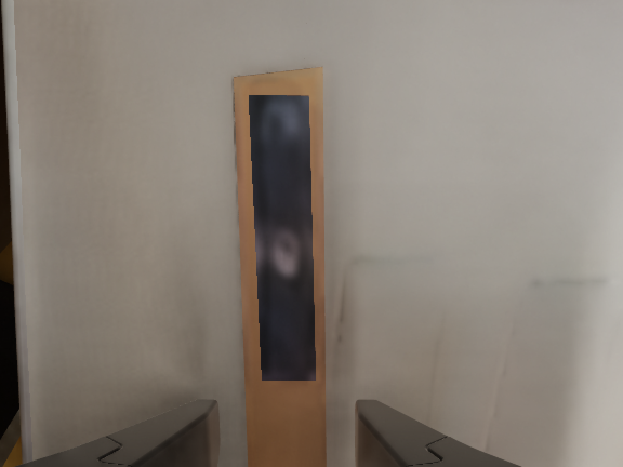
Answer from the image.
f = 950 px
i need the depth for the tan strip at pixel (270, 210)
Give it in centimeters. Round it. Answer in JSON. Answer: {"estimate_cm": 17}
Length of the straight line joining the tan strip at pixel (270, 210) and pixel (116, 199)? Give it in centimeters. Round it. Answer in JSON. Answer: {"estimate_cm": 3}
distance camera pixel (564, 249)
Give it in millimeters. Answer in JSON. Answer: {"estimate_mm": 175}
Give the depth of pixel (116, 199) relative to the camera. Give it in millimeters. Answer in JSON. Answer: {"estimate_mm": 174}
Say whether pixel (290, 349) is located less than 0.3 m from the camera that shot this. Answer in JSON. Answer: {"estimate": true}
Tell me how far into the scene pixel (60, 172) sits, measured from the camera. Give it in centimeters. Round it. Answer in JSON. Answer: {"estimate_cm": 17}
